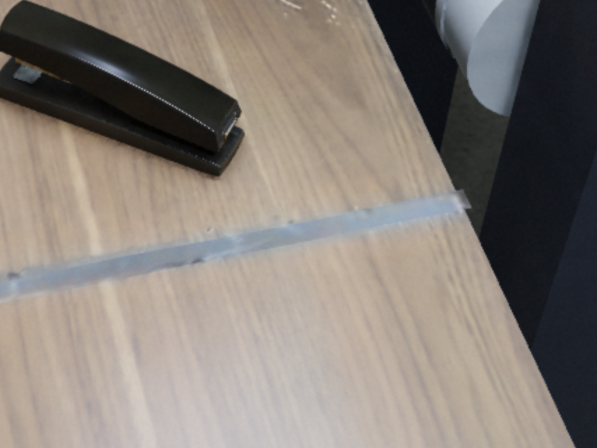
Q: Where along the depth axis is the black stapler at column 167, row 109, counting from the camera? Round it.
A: 90 centimetres
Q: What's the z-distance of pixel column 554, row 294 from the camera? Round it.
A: 143 centimetres
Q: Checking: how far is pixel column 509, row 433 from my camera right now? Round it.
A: 83 centimetres
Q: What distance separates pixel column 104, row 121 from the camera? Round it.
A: 93 centimetres
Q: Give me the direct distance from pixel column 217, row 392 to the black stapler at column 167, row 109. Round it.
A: 18 centimetres
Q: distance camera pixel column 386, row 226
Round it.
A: 91 centimetres
